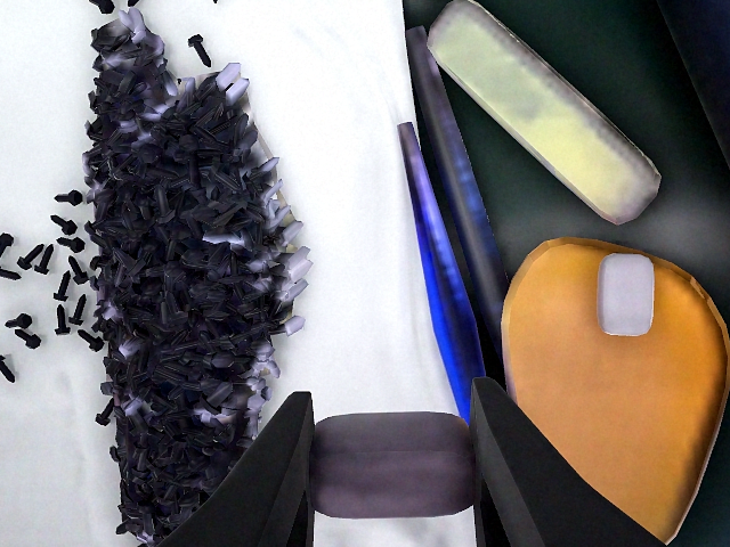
the heaped black screws seen at (108, 266) → the spot at pixel (640, 495) length ... 15.6 centimeters
camera depth of the heaped black screws seen at (108, 266) ... 21.2 centimeters
the spot at pixel (168, 285) distance from viewpoint ... 20.7 centimeters
range to the spot at pixel (468, 228) ... 19.8 centimeters
